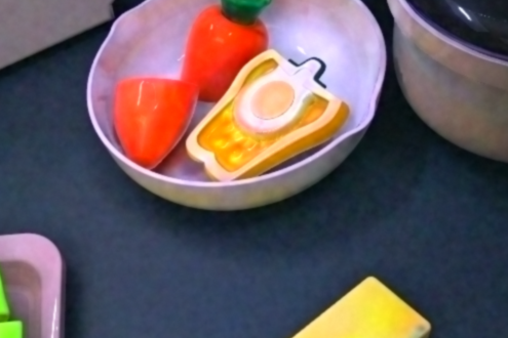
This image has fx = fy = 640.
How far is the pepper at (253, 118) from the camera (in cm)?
24.0
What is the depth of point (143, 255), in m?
0.250
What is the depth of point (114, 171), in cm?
27.4
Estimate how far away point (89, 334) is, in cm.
23.7
